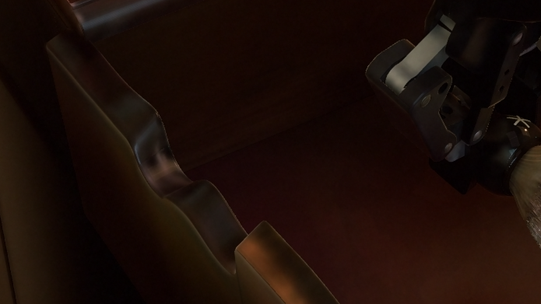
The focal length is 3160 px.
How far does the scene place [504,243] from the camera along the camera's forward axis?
1.39m

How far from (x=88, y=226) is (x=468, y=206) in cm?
18.7

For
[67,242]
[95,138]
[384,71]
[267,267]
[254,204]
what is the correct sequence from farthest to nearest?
1. [67,242]
2. [254,204]
3. [95,138]
4. [384,71]
5. [267,267]

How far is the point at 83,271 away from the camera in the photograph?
1522mm

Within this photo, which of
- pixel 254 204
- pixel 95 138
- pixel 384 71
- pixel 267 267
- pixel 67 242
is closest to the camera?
pixel 267 267

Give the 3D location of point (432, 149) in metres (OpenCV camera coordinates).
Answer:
(0.065, -0.001, 1.279)

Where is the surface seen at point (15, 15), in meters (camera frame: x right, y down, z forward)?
(-0.116, -0.062, 1.433)

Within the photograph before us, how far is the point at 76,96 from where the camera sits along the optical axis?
4.372 ft

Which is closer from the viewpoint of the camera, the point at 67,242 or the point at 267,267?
the point at 267,267

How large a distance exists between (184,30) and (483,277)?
0.555 ft

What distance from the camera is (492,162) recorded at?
1322 millimetres

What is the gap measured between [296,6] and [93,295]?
204mm

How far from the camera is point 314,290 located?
1.16 metres

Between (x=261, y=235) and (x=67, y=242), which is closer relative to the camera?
(x=261, y=235)

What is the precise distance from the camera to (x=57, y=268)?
5.158 ft

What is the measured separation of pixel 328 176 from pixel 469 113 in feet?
0.49

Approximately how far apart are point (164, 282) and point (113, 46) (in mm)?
109

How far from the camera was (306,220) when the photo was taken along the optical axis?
140.9cm

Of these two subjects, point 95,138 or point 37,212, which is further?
point 37,212

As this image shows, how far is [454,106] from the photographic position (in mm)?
1302

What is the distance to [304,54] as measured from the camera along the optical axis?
1.42 m

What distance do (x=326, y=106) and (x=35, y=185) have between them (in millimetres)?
175

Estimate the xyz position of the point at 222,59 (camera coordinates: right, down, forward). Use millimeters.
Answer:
(-21, -41, 1400)
